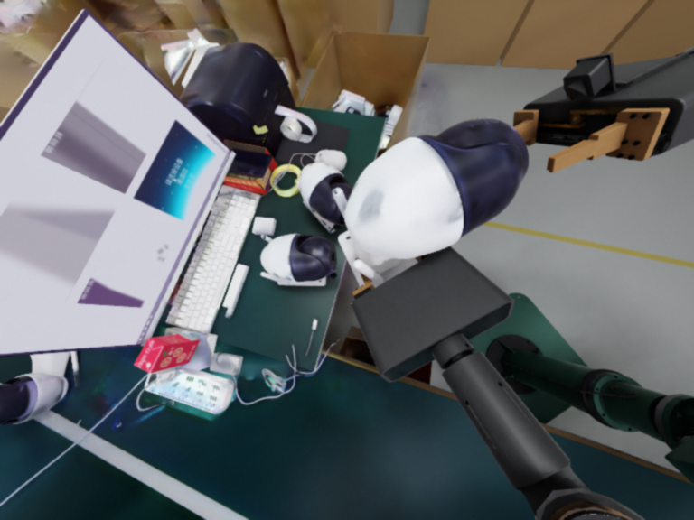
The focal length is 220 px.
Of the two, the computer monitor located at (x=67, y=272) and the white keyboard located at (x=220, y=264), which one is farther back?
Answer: white keyboard
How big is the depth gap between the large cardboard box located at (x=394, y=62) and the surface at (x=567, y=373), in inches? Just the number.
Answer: 15.3
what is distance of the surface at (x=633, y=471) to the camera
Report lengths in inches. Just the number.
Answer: 19.4
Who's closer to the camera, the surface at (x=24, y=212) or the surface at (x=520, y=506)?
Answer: surface at (x=24, y=212)
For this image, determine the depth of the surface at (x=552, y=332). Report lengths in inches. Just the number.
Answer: 40.5
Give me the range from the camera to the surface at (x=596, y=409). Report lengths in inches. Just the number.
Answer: 23.0
